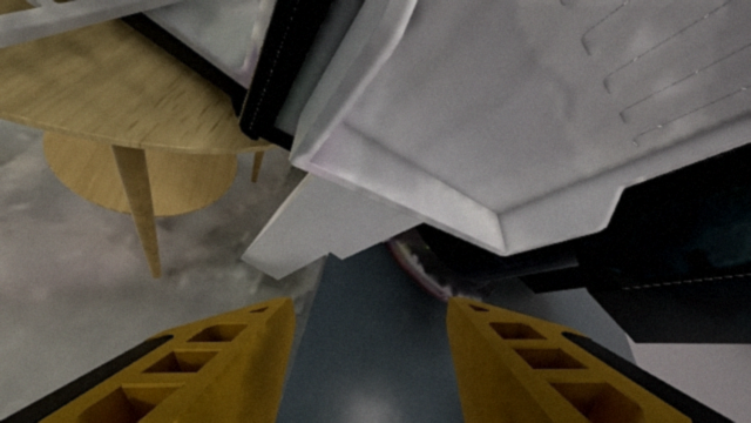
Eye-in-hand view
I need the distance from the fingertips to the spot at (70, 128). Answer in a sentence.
The distance from the fingertips to the spot at (70, 128) is 26.7 cm.
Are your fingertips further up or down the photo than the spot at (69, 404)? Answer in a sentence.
The fingertips are further up in the photo.
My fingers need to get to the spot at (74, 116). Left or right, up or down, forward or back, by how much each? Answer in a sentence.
Relative to the gripper's fingertips, the spot at (74, 116) is positioned 23.2 cm left, 6.4 cm up and 13.0 cm forward.
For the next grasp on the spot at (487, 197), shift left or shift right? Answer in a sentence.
Compared with the jaws, the spot at (487, 197) is off to the right.
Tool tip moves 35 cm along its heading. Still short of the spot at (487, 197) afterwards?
no
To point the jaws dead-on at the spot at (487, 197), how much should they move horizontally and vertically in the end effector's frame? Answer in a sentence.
To center the spot at (487, 197) on the tool axis, the gripper moves 15.5 cm right and 4.1 cm down.
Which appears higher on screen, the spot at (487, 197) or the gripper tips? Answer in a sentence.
The spot at (487, 197) is higher in the shot.
